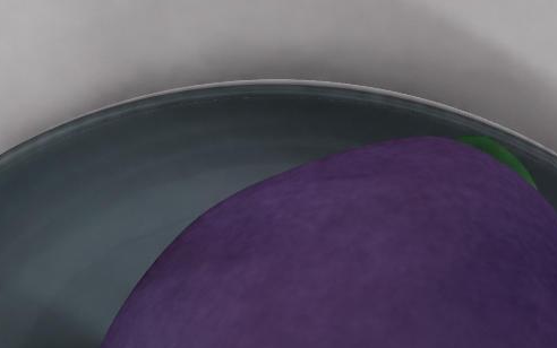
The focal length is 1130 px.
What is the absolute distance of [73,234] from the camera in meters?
0.292

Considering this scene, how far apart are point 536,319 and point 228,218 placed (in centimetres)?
4.1

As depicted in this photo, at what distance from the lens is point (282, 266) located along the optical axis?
0.135m

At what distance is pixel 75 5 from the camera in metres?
0.281

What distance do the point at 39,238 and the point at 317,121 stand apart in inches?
3.10

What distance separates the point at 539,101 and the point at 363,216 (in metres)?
0.152

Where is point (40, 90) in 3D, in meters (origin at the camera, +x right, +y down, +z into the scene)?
(-0.060, -0.021, 0.289)

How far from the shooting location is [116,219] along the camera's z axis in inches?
11.43

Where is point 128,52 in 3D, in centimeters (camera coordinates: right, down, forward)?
(-3.7, -3.0, 28.4)

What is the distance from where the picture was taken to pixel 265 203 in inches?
5.70

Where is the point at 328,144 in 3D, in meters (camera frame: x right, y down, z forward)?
(0.012, -0.007, 0.278)

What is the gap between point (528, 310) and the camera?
0.440ft

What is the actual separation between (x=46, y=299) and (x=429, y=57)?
0.117 meters

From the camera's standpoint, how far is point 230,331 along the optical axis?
5.20 inches

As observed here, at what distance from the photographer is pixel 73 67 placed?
0.938 ft

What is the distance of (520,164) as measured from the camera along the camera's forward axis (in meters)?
0.168
